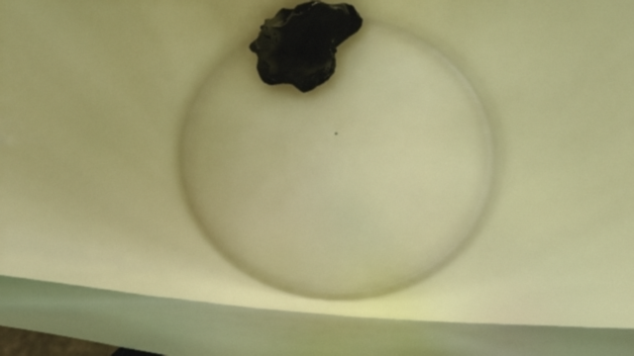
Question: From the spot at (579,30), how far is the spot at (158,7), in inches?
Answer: 8 inches

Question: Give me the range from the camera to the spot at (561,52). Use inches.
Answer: 7 inches

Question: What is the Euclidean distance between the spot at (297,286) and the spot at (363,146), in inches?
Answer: 4 inches

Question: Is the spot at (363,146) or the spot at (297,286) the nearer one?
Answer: the spot at (297,286)

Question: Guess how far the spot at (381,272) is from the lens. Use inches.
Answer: 8 inches

